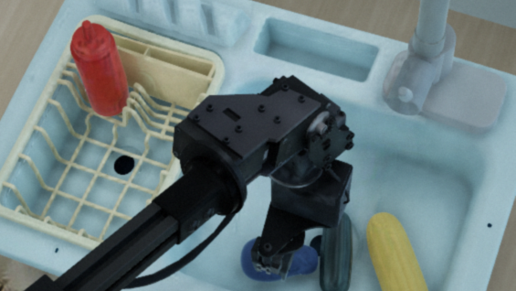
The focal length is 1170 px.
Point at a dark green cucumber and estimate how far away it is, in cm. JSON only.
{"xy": [335, 279], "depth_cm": 87.4}
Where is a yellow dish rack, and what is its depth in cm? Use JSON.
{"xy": [181, 86], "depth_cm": 92.9}
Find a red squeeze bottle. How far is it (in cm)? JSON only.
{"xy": [89, 45], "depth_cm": 86.5}
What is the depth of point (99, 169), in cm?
94.2
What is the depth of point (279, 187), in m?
0.779
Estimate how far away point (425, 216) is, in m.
0.916
